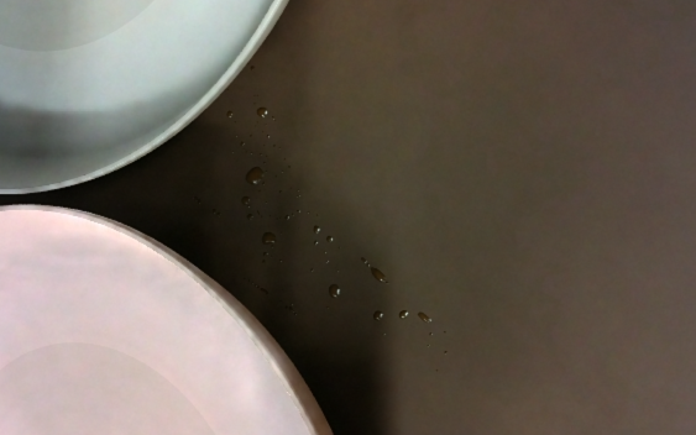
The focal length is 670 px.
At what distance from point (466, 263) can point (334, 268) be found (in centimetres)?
3.1

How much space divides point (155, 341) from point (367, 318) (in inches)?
2.30

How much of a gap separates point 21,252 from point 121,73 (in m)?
0.059

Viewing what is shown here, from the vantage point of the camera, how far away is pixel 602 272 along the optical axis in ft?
0.434

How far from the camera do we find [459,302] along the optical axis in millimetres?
144

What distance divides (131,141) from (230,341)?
0.057 metres

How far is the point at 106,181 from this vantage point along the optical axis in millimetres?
183

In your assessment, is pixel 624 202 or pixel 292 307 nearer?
pixel 624 202

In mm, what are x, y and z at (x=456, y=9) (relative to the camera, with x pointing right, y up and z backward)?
(24, 45, -144)

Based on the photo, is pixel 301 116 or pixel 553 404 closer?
pixel 553 404

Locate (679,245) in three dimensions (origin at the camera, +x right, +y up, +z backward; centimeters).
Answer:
(6.3, -0.5, -12.7)

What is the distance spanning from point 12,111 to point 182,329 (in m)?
0.080

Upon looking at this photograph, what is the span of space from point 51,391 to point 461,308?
0.118 m

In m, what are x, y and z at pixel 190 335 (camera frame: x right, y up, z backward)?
(-0.039, -0.030, -0.168)

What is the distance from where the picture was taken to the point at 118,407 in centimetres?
17.7

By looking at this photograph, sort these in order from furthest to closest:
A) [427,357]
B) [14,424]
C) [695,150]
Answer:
[14,424]
[427,357]
[695,150]

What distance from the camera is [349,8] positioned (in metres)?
0.154

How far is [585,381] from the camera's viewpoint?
134mm

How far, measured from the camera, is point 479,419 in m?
0.142

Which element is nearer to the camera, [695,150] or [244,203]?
[695,150]

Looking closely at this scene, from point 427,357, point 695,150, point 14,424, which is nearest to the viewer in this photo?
point 695,150

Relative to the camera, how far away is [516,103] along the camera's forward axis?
139mm

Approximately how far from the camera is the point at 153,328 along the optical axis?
17.3 centimetres
